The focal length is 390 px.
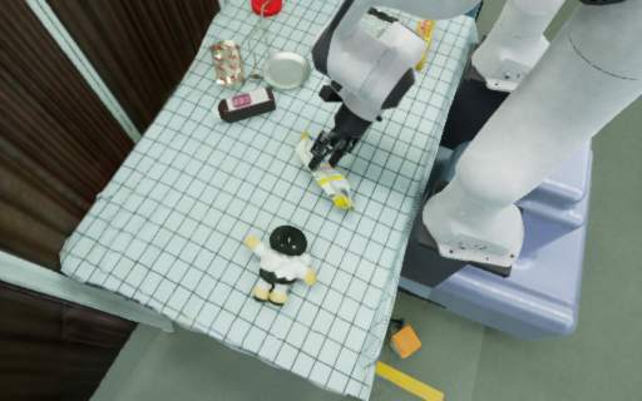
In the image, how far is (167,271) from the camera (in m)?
0.841

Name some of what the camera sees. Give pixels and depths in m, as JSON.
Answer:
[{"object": "red disc", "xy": [260, 8], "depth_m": 1.145}, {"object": "silver package", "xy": [230, 64], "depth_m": 1.032}, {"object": "plate", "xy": [289, 64], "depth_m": 1.079}, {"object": "plush toy", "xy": [281, 271], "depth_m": 0.785}, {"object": "orange block", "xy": [409, 343], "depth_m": 1.435}, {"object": "dark bottle", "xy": [262, 103], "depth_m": 0.969}]

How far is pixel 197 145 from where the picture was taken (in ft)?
3.176

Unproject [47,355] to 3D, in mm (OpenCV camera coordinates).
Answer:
(-631, 356, 890)

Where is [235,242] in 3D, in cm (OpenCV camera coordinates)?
(-19.3, 9.5, 87.0)

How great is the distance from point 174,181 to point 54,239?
10.83 inches

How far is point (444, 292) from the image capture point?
48.40 inches

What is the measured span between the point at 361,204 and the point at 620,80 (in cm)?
57.7

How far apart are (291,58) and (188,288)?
672 mm

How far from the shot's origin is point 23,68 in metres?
0.728

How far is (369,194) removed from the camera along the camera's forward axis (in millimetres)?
921

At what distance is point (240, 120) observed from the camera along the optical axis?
0.998 meters

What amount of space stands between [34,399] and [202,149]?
0.716 meters

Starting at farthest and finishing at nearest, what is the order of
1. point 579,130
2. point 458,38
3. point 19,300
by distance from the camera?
point 458,38
point 19,300
point 579,130

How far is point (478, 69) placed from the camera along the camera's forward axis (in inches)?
41.43

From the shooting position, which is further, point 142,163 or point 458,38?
point 458,38

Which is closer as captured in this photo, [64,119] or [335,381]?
[335,381]

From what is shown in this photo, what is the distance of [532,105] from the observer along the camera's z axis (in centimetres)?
46.8
